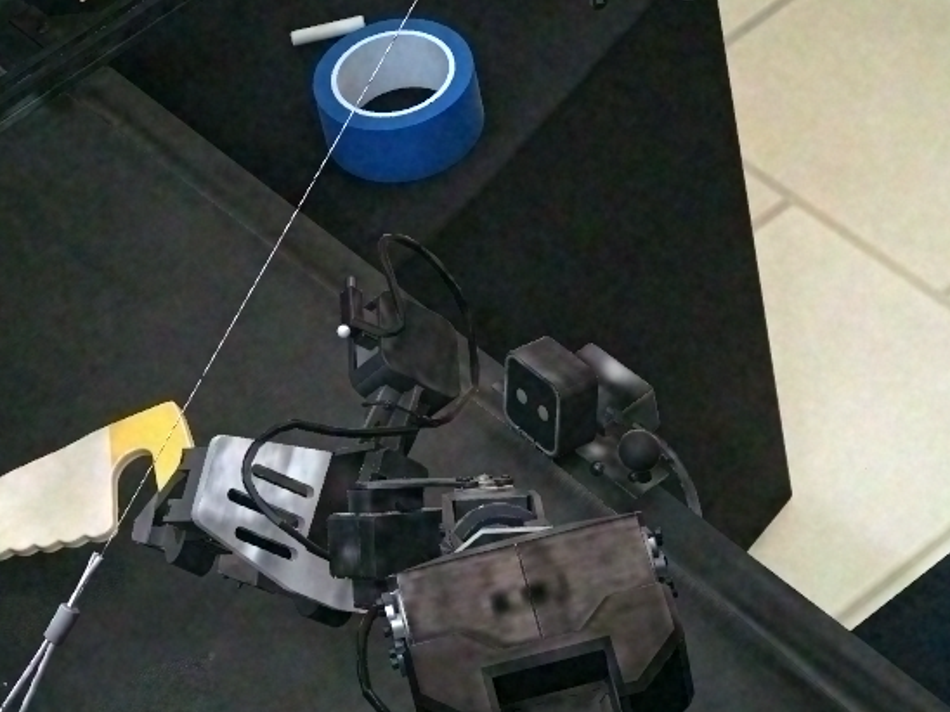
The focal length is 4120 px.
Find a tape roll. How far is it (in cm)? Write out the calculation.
Pixel: (429, 49)
Edges: (321, 119), (476, 81)
Span in the image = sqrt((476 - 321)^2 + (119 - 81)^2) = 160 px
Physical span: about 10.0 cm
Depth = focal length * physical span / span in the image = 4120 * 10.0 / 160 = 257.5 cm
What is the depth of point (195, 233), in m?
2.296
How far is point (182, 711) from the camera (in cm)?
206.5
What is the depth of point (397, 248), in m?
2.548
